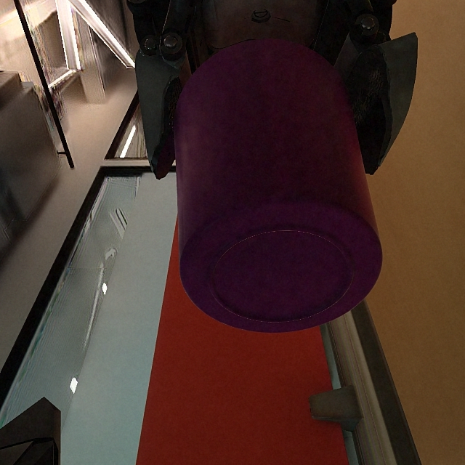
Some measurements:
How far do I shift left or right to line up with the spot at (308, 303) (cm)? Answer in a sentence.
The sideways correction needed to align the end effector with the spot at (308, 303) is 1.2 centimeters right.
What's the image-vertical offset of the spot at (308, 303) from the gripper's line in the wrist camera (cm)? Answer in a sentence.
The TCP, moving up or down in the tool frame to center on the spot at (308, 303), needs to go 2.3 centimeters up.
What move in the plane normal to the approach direction makes the tool tip face the spot at (296, 74) head-on (cm)? Answer in a sentence.
The lateral and vertical move bringing the gripper in line with the spot at (296, 74) is 1.1 centimeters right and 9.3 centimeters up.
State the lateral offset of the spot at (147, 127) with respect to the gripper tips. [cm] Answer in a sentence.
The TCP must translate sideways to align with the spot at (147, 127), by 4.3 centimeters left.
find the forward offset of the spot at (296, 74) from the fingertips along the gripper's pointing direction
[cm] Answer in a sentence.
The gripper's remaining advance to be level with the spot at (296, 74) is 4.0 centimeters.
Please report the distance between the lens and the spot at (308, 303). [cm] Answer in a sentence.
In this image, the depth of the spot at (308, 303) is roughly 10.5 centimeters.
fingertips to the spot at (147, 127), forward component along the tool axis only (cm)? Answer in a sentence.
Projected onto the approach axis, the distance from the fingertips to the spot at (147, 127) comes to 6.7 centimeters.
